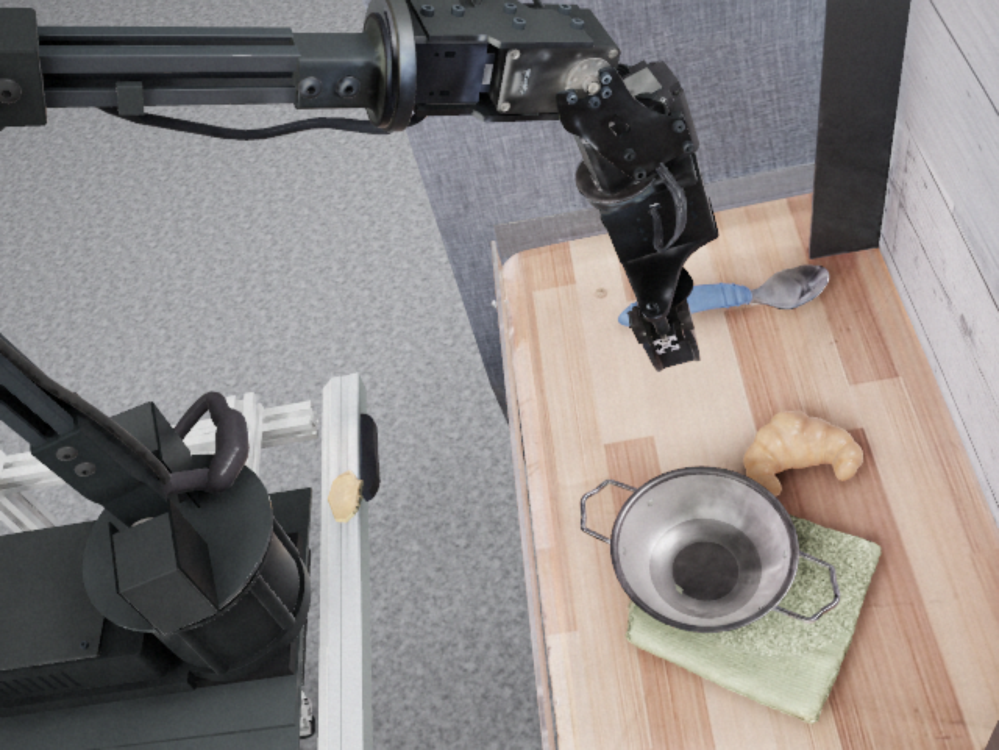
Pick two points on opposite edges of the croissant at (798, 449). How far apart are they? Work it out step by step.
True size ≈ 6.3 cm
Edges: (743, 462), (852, 437)
Size in pixels = √((852 − 743)² + (462 − 437)²) = 112 px
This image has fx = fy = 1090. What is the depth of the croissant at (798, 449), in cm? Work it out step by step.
Distance from the camera = focal length × true size / size in pixels = 1090 × 6.3 / 112 = 61.3 cm
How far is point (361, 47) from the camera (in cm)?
39.3
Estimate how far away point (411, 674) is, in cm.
124.5
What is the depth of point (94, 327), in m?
1.686
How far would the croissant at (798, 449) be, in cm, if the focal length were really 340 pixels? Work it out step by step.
Distance from the camera = focal length × true size / size in pixels = 340 × 6.3 / 112 = 19.1 cm
